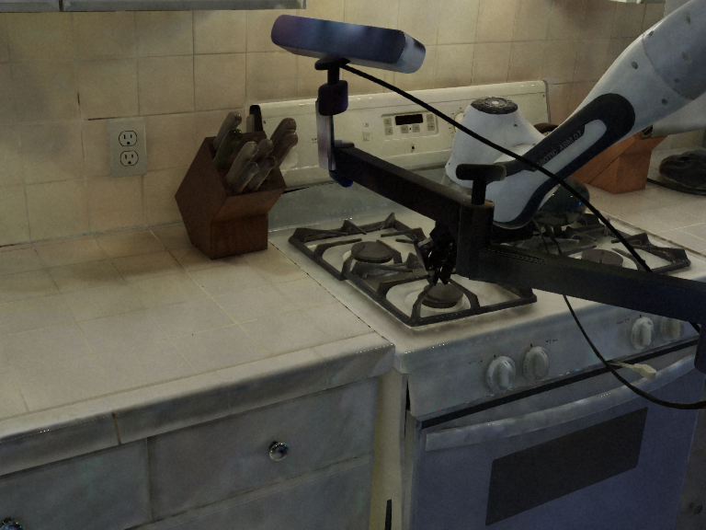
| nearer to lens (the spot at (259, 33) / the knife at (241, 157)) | the knife at (241, 157) |
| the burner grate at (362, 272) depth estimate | 1.46 m |
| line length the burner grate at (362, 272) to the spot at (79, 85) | 0.62 m |
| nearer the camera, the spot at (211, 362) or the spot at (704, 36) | the spot at (704, 36) |
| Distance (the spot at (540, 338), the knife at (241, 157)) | 0.58 m |
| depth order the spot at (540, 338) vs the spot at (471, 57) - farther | the spot at (471, 57) |
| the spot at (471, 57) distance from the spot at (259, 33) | 0.54 m |
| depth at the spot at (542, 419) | 1.37 m |
